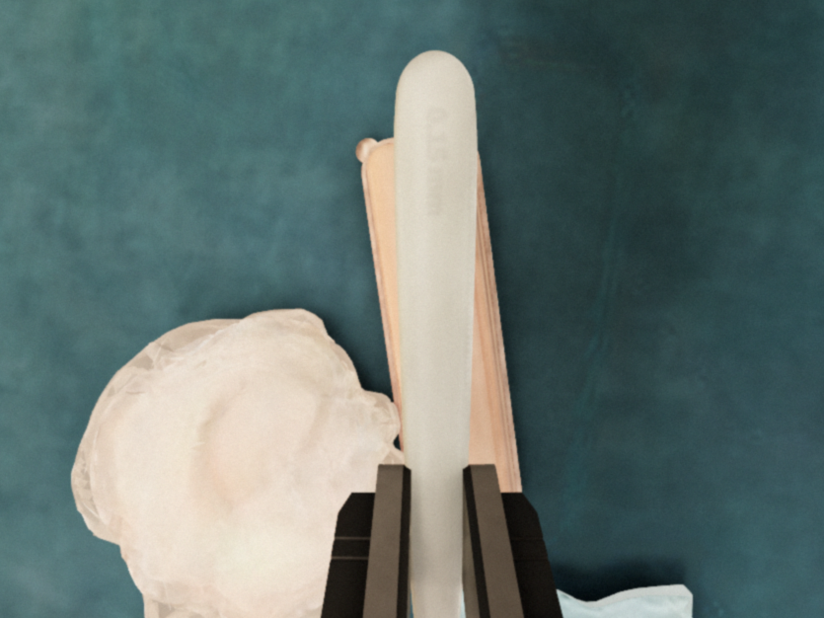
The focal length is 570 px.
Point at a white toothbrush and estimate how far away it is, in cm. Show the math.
Location: (435, 195)
Opposite edges: (400, 366), (471, 366)
Apparent span = 471 − 400 = 71 px
Actual span ≈ 1.4 cm
Distance = focal length × actual span ÷ apparent span = 570 × 1.4 ÷ 71 = 11.2 cm
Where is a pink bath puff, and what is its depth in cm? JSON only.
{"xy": [226, 509], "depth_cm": 19.4}
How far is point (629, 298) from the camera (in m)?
0.245
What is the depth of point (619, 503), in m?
0.253
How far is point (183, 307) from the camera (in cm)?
27.1
